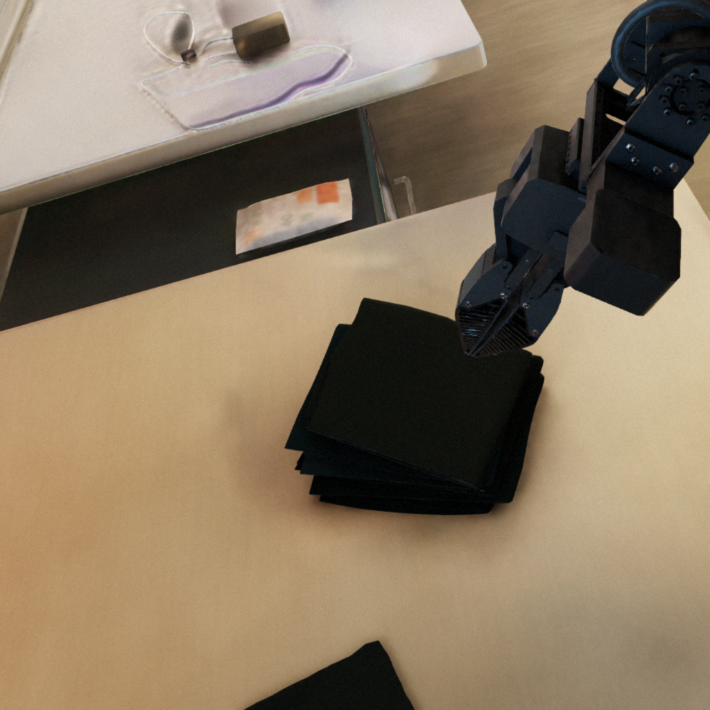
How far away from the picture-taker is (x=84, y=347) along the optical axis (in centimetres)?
110.1

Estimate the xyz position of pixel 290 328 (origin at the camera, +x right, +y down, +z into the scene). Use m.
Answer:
(-0.067, -0.027, 1.022)

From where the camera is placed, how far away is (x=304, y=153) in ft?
4.996

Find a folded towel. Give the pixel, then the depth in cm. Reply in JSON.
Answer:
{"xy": [437, 421], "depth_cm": 80.5}

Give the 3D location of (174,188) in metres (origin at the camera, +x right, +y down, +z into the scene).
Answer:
(-0.283, -0.261, 1.560)

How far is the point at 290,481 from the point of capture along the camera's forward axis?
87.1 centimetres

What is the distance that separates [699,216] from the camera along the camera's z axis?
3.170 ft

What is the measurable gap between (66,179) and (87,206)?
0.642 ft

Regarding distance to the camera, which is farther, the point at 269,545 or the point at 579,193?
the point at 269,545

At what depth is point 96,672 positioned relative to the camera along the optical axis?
785 mm

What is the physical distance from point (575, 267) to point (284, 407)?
51.0cm

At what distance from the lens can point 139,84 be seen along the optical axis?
1534 mm

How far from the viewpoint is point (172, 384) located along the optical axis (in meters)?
1.012

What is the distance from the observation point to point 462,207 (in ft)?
3.566

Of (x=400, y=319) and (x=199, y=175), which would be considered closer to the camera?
(x=400, y=319)

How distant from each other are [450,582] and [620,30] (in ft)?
1.404

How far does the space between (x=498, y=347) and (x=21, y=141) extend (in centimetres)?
107.4

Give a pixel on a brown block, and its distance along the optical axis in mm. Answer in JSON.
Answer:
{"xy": [253, 33], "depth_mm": 1468}

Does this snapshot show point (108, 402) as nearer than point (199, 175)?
Yes
